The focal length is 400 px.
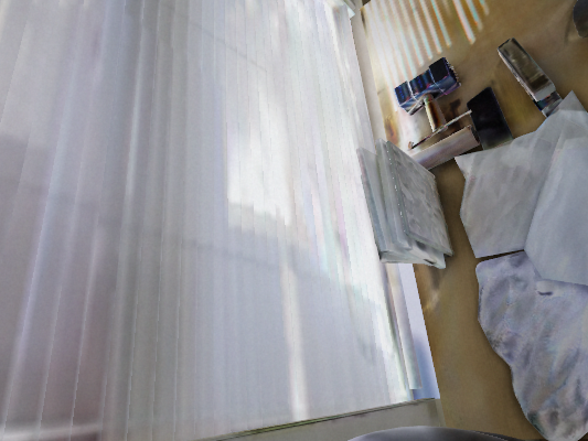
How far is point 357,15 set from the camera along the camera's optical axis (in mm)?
997

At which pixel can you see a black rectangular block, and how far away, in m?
(481, 104), 0.665 m

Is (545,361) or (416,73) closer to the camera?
(545,361)

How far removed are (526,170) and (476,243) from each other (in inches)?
5.10

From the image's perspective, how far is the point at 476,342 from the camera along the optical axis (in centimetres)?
59.2

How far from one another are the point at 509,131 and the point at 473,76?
0.458 feet

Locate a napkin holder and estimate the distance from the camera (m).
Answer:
(394, 181), 0.569 m

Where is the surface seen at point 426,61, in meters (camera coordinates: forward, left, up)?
(0.776, -0.264, 0.315)

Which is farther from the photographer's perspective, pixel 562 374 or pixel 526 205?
pixel 526 205

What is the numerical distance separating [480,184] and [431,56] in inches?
11.82

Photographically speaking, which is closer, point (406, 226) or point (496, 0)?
point (406, 226)

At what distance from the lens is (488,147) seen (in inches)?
25.22

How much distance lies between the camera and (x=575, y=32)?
60.1 cm

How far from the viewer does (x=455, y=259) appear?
2.110ft

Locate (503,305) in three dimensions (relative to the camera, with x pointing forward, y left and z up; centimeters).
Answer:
(56.0, -30.2, -12.2)

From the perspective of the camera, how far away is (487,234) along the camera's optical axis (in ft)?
1.973

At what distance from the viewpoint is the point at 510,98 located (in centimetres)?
64.5

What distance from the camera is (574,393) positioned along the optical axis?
473mm

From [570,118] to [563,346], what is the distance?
323 millimetres

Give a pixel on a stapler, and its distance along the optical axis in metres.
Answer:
(522, 66), 0.596 metres
